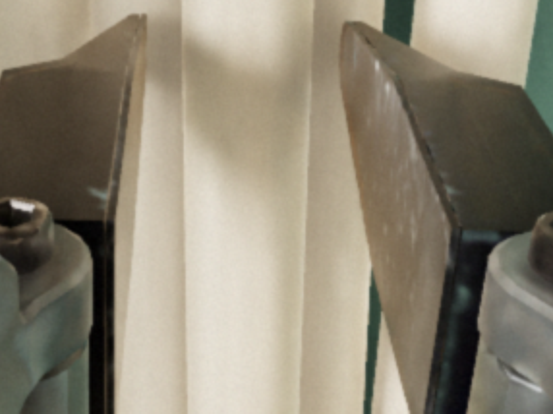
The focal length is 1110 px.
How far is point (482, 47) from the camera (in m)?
0.14
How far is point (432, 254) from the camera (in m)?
0.09
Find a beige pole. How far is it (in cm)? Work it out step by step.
Position in the image: (260, 132)
Edge pixels: (183, 104), (309, 104)
Apparent size = 309 - 183 = 126 px
Physical size ~ 1.5 cm
Depth = focal length * physical size / apparent size = 1110 * 1.5 / 126 = 13.2 cm
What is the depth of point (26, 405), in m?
0.07
